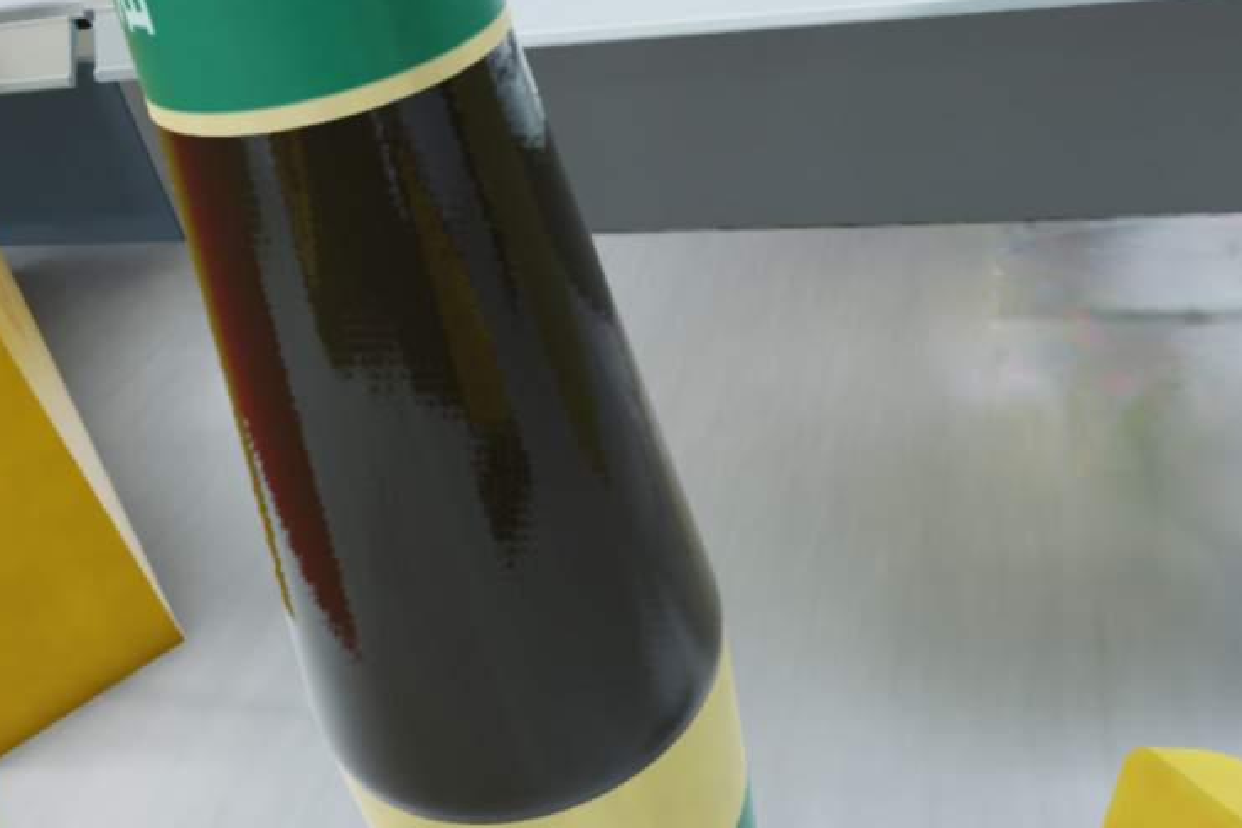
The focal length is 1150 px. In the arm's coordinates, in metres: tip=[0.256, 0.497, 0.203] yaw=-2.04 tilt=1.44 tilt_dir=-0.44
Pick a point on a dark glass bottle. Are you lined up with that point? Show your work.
Dark glass bottle: at (604, 823)
Going straight down, the gripper lands: below the picture
Gap right in the picture ≈ -0.005 m
Gap up in the picture ≈ 0.034 m
Picture right, in the arm's axes = (cos(yaw), sin(yaw)) = (cos(-2.04), sin(-2.04)) = (-0.452, -0.892)
Picture up, in the arm's axes = (-sin(yaw), cos(yaw)) = (0.892, -0.452)
Move = gap right · picture right + gap up · picture up = -0.005 · (-0.452, -0.892) + 0.034 · (0.892, -0.452) = (0.033, -0.011) m
Goal = tip + move = (0.256, 0.497) + (0.033, -0.011) = (0.289, 0.486) m
Distance to move = √(0.033² + (-0.011)²) = 0.035 m
Lined up (within 0.02 m)? 0.035 ≥ 0.02, so no
